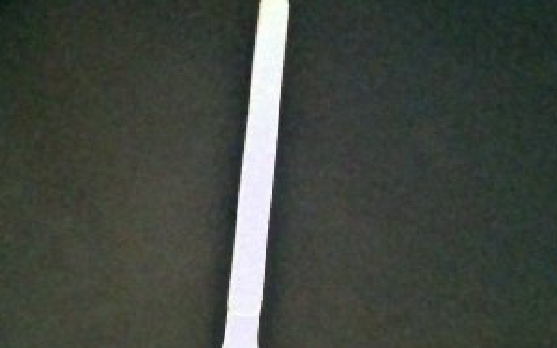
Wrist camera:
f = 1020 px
The point at (202, 343) has a depth from the camera of 18 cm.
A straight line from the point at (310, 84) to the point at (107, 174) would be 4 cm long.
Relative to the camera, the point at (107, 174) sits at a depth of 19 cm.
The estimated depth of the point at (334, 66) from the camera is 20 cm.
The camera is separated from the point at (338, 73) by 20 cm.
The point at (310, 84) has a depth from the camera of 20 cm.
Along the camera's viewing axis, the point at (459, 53) is 20 cm out.
